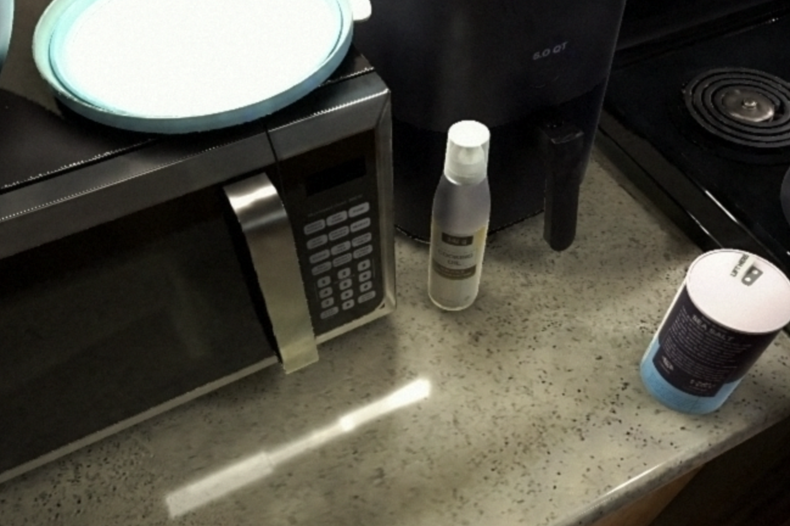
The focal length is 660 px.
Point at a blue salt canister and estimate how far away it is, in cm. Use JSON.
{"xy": [692, 356], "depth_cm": 56.0}
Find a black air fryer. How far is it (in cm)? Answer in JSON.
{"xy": [539, 143], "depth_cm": 62.2}
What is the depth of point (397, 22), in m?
0.551
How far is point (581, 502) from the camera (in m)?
0.575
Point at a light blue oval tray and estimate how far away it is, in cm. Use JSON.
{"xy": [235, 39], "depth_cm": 47.9}
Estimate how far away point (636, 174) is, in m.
0.802
